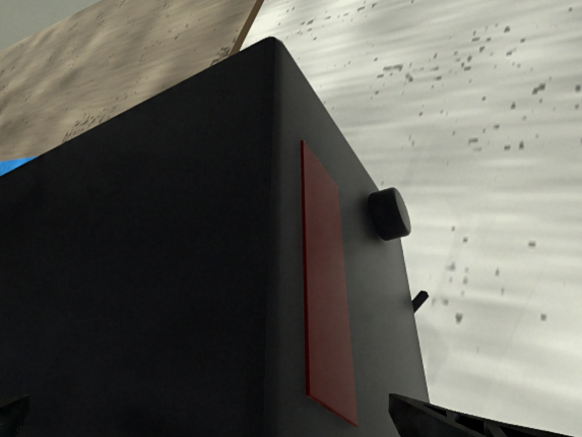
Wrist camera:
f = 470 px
deeper of the spot at pixel (505,425) and the spot at pixel (41,165) - The spot at pixel (41,165)
measured distance the spot at pixel (314,290) to the spot at pixel (41,165) - 16 cm
the spot at pixel (143,420) camera depth - 11 cm
further back: the spot at pixel (357,266) or the spot at pixel (314,290) - The spot at pixel (357,266)
